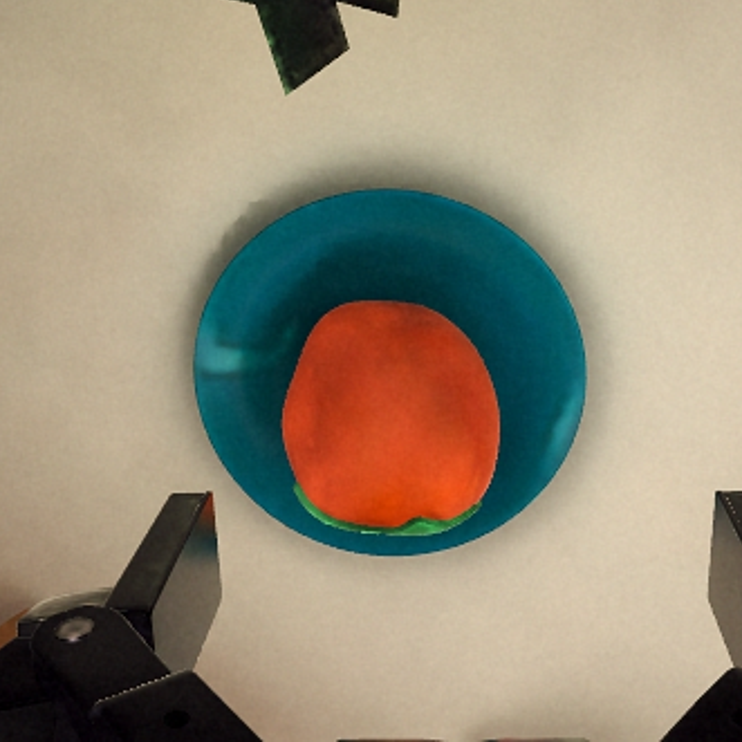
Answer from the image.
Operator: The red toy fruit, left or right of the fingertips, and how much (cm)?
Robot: Left: 1.7 cm.
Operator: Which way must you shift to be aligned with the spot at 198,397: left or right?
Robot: Left.
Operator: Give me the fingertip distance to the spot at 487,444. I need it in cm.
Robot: ~5.1 cm.
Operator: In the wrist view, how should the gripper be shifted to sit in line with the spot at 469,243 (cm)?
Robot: Right: 0.0 cm, then up: 3.1 cm.
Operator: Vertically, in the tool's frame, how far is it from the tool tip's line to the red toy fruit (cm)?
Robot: Up: 0.2 cm.
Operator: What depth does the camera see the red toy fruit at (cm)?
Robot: ~23.1 cm.
